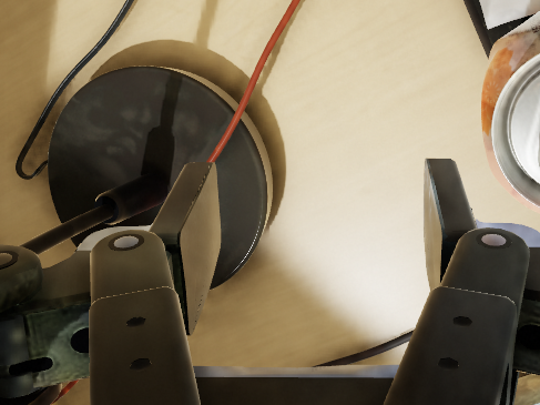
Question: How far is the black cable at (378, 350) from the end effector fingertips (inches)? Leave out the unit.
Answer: 9.2

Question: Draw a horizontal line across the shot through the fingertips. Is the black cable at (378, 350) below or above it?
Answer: Below

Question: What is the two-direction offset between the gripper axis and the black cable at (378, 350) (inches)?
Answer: 0.8 right and 6.5 down

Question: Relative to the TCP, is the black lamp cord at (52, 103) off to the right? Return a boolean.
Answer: False

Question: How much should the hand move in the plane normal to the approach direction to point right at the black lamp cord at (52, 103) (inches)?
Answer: 6.0 left and 1.9 down

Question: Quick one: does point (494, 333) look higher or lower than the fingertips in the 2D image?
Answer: Lower

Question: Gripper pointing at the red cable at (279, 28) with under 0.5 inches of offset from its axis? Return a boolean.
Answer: False

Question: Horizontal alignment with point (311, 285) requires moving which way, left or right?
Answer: left

